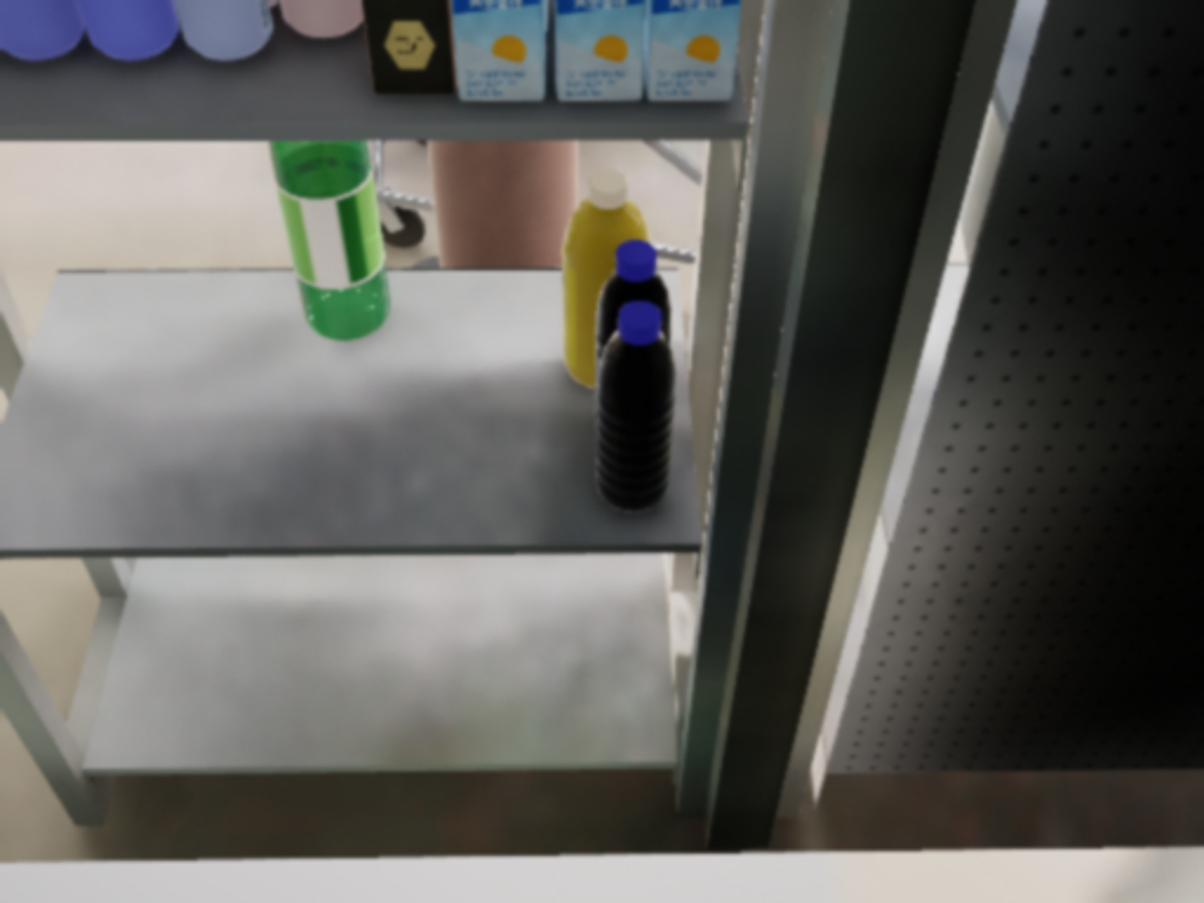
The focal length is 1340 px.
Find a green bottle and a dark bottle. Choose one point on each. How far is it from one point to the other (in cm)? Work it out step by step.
Green bottle: at (328, 224), depth: about 113.8 cm
Dark bottle: at (643, 464), depth: about 106.7 cm
Offset across the image: about 33.4 cm
Depth offset = 113.8 - 106.7 = 7.1 cm
Straight-line distance = sqrt(offset across the image^2 + depth offset^2) = sqrt(33.4^2 + 7.1^2) = 34.1 cm
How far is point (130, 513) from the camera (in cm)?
111.3
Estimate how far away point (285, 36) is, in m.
0.845
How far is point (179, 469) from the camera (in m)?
1.145
